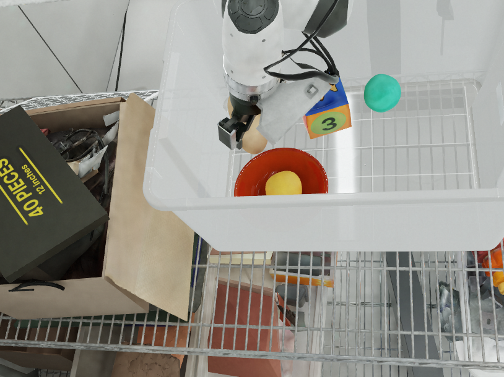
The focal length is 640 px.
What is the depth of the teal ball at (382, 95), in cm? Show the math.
True size ~ 6.7 cm
Edges: (382, 74), (382, 112)
Size in the image = 112 - 74 = 38 px
Depth = focal length * true size / size in the image = 640 * 6.7 / 38 = 112.8 cm
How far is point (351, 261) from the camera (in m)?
1.67
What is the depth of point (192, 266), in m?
1.12
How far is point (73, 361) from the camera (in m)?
1.52
